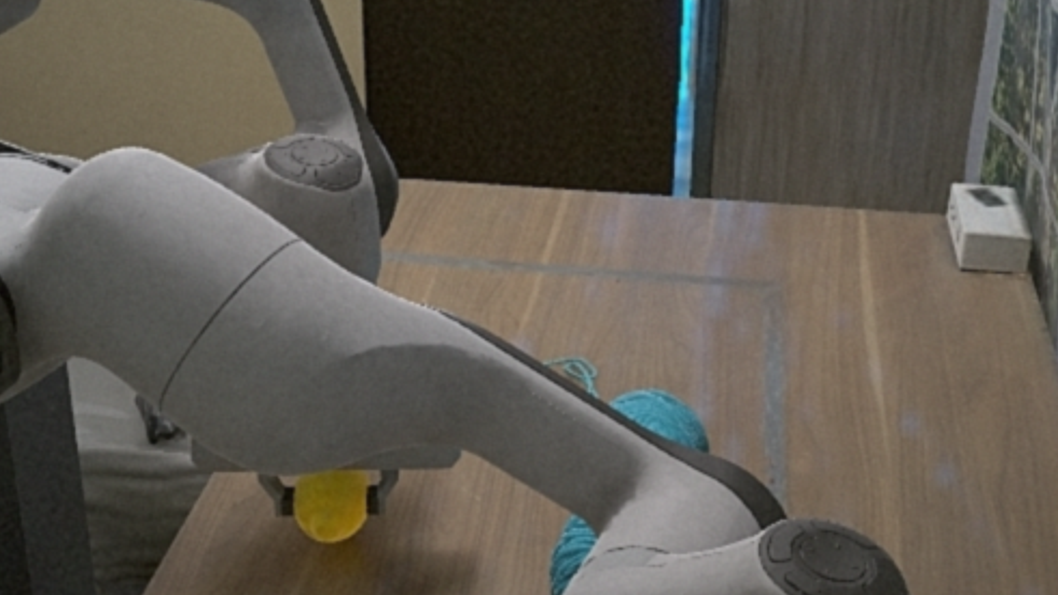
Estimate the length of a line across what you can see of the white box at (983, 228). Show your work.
Physical span ≈ 9.1 cm
Edge pixels: (950, 228), (1029, 228)
Apparent span = 1029 - 950 = 79 px
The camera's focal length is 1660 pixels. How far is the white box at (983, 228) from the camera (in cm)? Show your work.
Depth = focal length × physical span / apparent span = 1660 × 9.1 / 79 = 191.2 cm
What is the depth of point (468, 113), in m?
3.204
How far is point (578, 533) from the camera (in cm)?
115.8
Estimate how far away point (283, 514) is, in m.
1.272
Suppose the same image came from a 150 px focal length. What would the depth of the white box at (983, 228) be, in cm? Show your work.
Depth = focal length × physical span / apparent span = 150 × 9.1 / 79 = 17.3 cm
